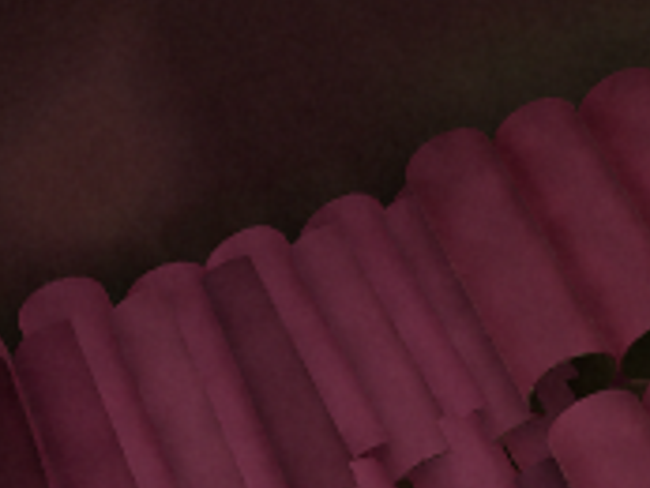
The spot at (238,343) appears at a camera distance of 1.32m.
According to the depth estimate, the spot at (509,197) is 1.31m from the camera.
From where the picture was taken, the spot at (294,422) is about 1.28m away.
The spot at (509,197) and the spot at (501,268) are 0.05m apart.
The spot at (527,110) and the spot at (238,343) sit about 0.21m from each other.
